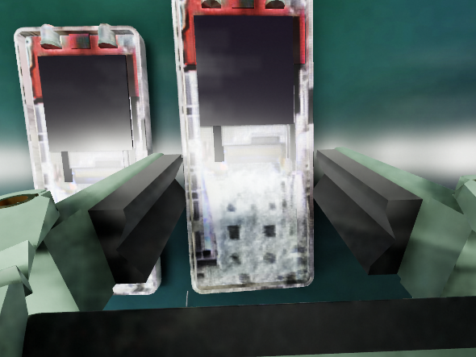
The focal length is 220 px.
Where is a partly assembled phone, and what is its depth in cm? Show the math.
Location: (216, 41)
Edge pixels: (180, 137), (312, 128)
Span in pixels = √((312 − 180)² + (137 − 128)²) = 132 px
Physical span ≈ 5.8 cm
Depth = focal length × physical span ÷ span in pixels = 220 × 5.8 ÷ 132 = 9.7 cm
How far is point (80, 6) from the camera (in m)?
0.108
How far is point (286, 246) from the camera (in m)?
0.104
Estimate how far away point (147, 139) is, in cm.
10.7
